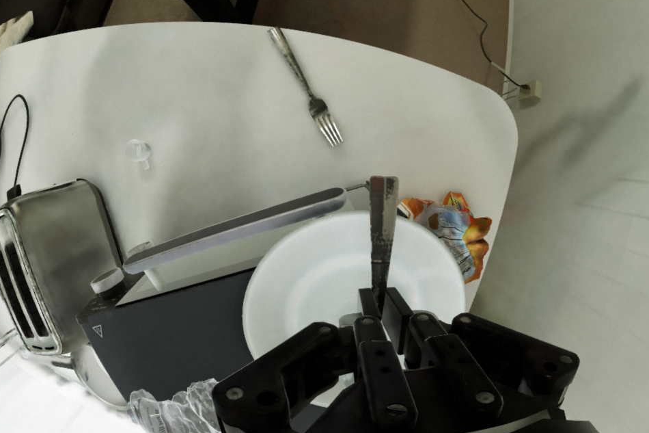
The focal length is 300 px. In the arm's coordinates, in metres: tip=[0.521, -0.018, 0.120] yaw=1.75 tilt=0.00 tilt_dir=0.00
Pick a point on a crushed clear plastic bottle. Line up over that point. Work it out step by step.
Crushed clear plastic bottle: at (175, 431)
Where the gripper would land: (362, 270)
Error right in the image ≈ -0.172 m
Error up in the image ≈ -0.155 m
Image right, in the arm's axes = (cos(yaw), sin(yaw)) = (cos(1.75), sin(1.75)) = (-0.178, 0.984)
Image up, in the arm's axes = (-sin(yaw), cos(yaw)) = (-0.984, -0.178)
Move = error right × image right + error up × image up = -0.172 × (-0.178, 0.984) + (-0.155) × (-0.984, -0.178) = (0.183, -0.142) m
New position = tip + move = (0.521, -0.018) + (0.183, -0.142) = (0.704, -0.160) m
Length of the move = √(0.183² + (-0.142)²) = 0.232 m
Lined up before the move (within 0.02 m)? 0.232 ≥ 0.02, so no
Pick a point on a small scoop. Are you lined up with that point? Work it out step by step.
Small scoop: at (135, 147)
Where the gripper would land: (362, 270)
Error right in the image ≈ -0.322 m
Error up in the image ≈ 0.126 m
Image right, in the arm's axes = (cos(yaw), sin(yaw)) = (cos(1.75), sin(1.75)) = (-0.178, 0.984)
Image up, in the arm's axes = (-sin(yaw), cos(yaw)) = (-0.984, -0.178)
Move = error right × image right + error up × image up = -0.322 × (-0.178, 0.984) + 0.126 × (-0.984, -0.178) = (-0.067, -0.339) m
New position = tip + move = (0.521, -0.018) + (-0.067, -0.339) = (0.454, -0.357) m
Length of the move = √((-0.067)² + (-0.339)²) = 0.346 m
Lined up (within 0.02 m)? 0.346 ≥ 0.02, so no
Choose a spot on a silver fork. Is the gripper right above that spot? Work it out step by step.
Silver fork: at (277, 36)
Where the gripper would land: (362, 270)
Error right in the image ≈ -0.092 m
Error up in the image ≈ 0.275 m
Image right, in the arm's axes = (cos(yaw), sin(yaw)) = (cos(1.75), sin(1.75)) = (-0.178, 0.984)
Image up, in the arm's axes = (-sin(yaw), cos(yaw)) = (-0.984, -0.178)
Move = error right × image right + error up × image up = -0.092 × (-0.178, 0.984) + 0.275 × (-0.984, -0.178) = (-0.254, -0.139) m
New position = tip + move = (0.521, -0.018) + (-0.254, -0.139) = (0.267, -0.157) m
Length of the move = √((-0.254)² + (-0.139)²) = 0.290 m
Lined up (within 0.02 m)? 0.290 ≥ 0.02, so no
